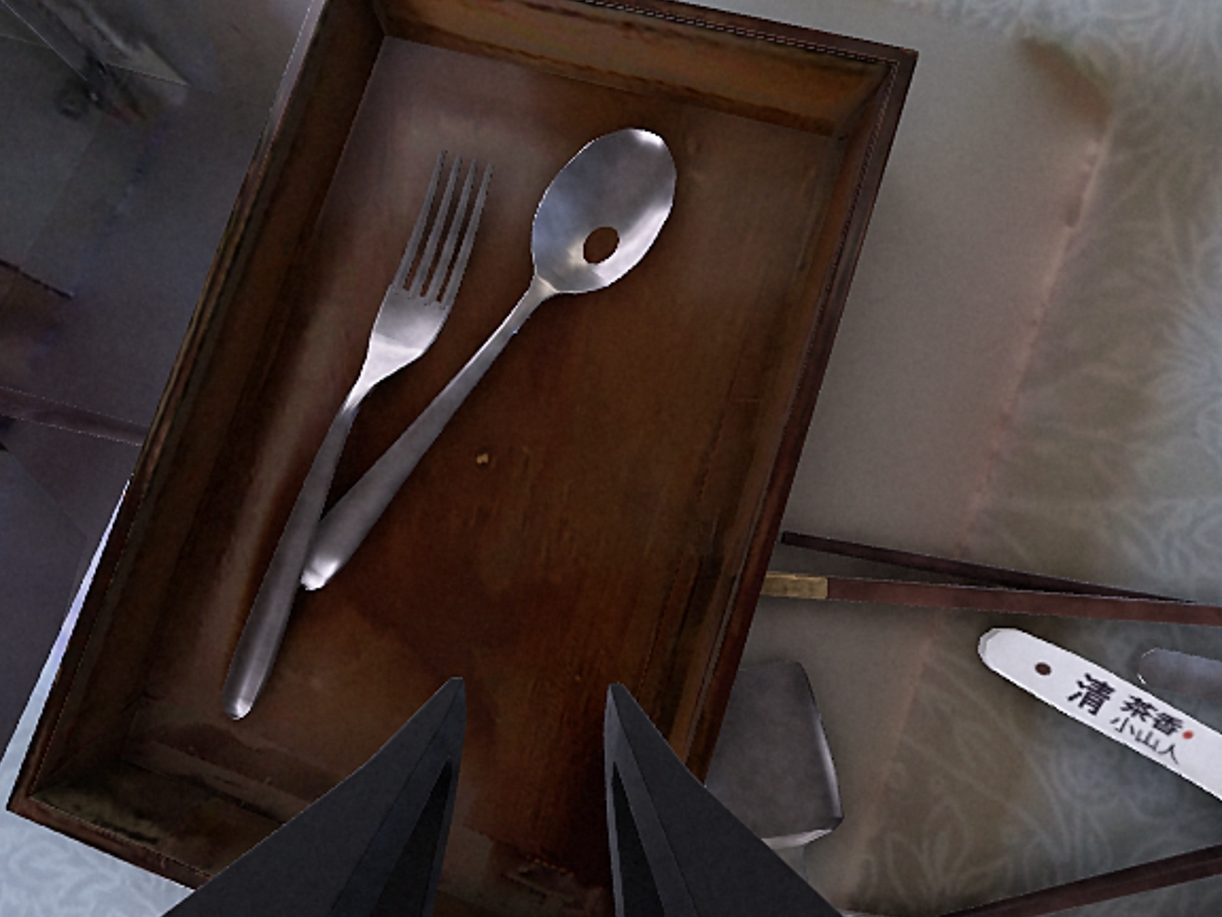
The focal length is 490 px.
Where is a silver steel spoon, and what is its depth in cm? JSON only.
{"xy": [626, 189], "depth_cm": 16.3}
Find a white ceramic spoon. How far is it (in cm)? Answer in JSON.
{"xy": [1046, 678], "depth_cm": 14.2}
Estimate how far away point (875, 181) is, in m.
0.134
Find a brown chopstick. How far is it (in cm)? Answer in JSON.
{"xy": [1087, 892], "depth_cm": 13.5}
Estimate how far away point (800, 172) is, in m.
0.162
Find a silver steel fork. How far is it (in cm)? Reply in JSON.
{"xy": [404, 323], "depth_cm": 16.8}
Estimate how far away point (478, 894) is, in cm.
15.0
